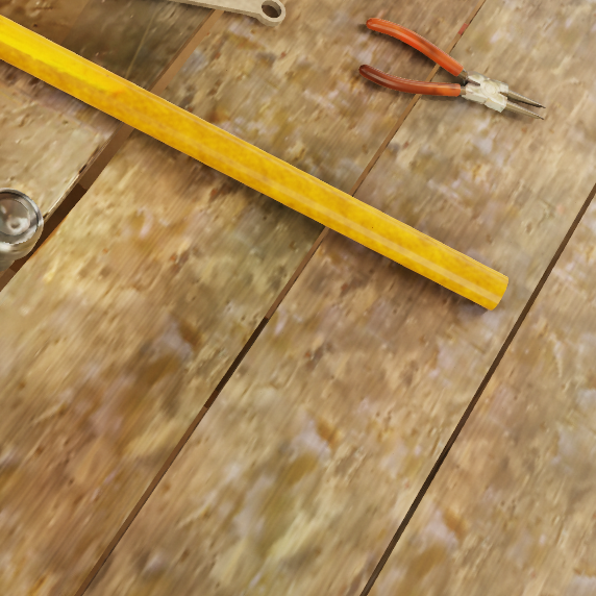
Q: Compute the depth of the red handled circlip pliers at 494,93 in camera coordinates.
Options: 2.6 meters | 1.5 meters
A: 1.5 meters
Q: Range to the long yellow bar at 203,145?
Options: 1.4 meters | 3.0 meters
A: 1.4 meters
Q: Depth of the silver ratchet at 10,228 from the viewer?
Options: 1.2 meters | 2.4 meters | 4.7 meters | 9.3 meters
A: 1.2 meters
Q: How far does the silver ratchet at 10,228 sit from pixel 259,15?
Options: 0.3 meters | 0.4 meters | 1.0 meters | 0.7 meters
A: 0.3 meters
